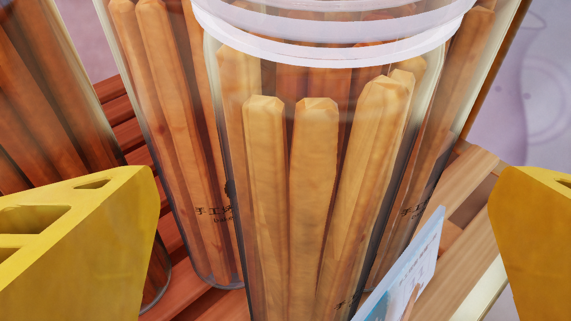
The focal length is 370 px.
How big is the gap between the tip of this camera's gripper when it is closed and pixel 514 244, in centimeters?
4.3

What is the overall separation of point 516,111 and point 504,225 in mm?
584

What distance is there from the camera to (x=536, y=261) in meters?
0.074

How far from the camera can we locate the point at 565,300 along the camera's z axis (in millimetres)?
67

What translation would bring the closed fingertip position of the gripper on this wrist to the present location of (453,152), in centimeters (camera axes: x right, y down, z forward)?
(14.0, -1.2, 24.5)

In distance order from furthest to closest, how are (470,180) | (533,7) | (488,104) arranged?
(488,104) > (533,7) > (470,180)

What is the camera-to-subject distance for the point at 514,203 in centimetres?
8.1

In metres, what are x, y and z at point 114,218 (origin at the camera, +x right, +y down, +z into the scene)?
(-0.031, 0.011, 0.069)

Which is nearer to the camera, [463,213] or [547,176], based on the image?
[547,176]

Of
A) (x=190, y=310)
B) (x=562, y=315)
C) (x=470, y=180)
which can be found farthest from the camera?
(x=470, y=180)

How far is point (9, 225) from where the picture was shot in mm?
63

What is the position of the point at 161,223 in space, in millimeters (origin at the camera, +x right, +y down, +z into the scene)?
(-85, 43, 257)

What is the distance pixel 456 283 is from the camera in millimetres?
228

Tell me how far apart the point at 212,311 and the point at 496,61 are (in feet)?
0.891

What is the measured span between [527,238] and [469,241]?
0.621 ft

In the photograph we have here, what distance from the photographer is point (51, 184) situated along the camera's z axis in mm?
71

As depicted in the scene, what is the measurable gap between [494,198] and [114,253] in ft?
0.272

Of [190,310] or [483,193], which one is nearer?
[190,310]

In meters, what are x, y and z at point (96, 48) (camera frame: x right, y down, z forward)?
(-0.191, -0.113, 0.379)

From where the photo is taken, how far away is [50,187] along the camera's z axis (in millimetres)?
70

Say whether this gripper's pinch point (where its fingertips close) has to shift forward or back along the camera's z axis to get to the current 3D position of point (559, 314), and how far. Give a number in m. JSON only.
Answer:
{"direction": "back", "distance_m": 0.018}

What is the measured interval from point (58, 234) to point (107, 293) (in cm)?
1.8

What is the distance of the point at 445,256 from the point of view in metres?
0.240

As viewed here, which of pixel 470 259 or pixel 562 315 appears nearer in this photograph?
pixel 562 315

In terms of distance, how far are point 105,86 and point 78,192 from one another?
0.338 meters

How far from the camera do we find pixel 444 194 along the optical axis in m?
0.275

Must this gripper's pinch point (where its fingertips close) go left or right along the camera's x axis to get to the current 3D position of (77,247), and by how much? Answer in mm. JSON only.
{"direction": "left", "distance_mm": 40}
